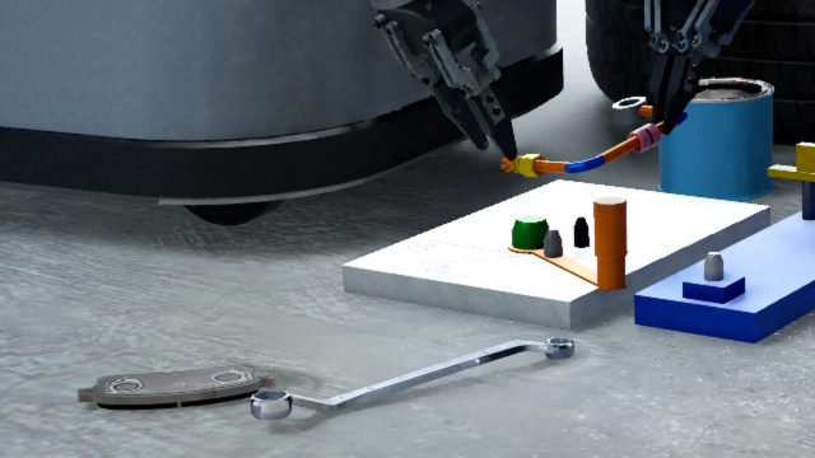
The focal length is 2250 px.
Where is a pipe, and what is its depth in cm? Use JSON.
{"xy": [614, 150], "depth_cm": 168.7}
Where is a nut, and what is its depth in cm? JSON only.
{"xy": [530, 159], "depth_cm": 171.0}
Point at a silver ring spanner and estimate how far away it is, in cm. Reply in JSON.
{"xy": [276, 409], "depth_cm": 138.2}
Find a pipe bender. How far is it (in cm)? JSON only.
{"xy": [499, 271], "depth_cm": 163.9}
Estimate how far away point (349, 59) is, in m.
1.77
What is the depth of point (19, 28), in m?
1.78
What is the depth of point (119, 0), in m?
1.73
